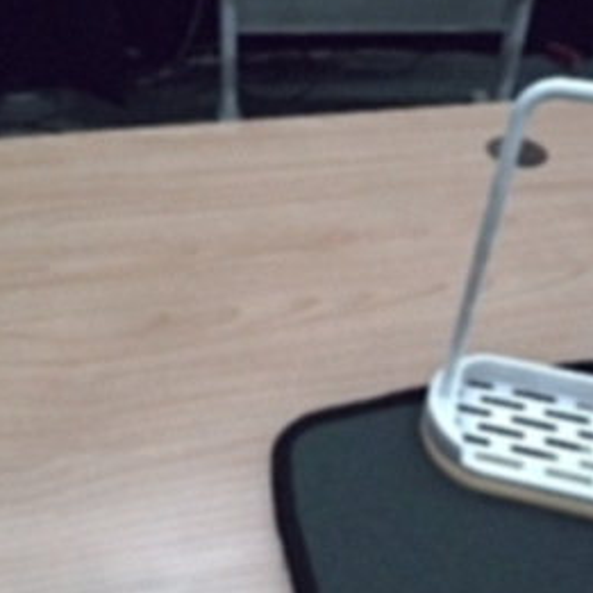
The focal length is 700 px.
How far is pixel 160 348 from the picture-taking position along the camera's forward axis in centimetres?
39.7

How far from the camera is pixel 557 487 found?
1.039ft

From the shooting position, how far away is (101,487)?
32.7cm

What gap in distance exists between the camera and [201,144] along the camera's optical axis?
1.872 ft

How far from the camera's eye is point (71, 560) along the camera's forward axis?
0.300m

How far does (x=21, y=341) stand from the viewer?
1.298 feet

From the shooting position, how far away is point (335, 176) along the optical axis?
0.543m

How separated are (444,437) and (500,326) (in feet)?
0.399

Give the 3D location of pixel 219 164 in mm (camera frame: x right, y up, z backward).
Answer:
(-61, 103, -548)

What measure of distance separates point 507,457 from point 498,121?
0.375 m

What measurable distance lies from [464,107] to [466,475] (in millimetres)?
405

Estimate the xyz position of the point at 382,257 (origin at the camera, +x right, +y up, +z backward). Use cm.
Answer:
(5.7, 2.5, -46.9)

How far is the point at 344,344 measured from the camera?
40.7cm

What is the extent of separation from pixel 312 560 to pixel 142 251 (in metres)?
0.244

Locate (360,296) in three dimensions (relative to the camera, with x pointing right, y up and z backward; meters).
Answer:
(0.039, 0.000, -0.439)

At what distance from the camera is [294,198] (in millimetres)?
517
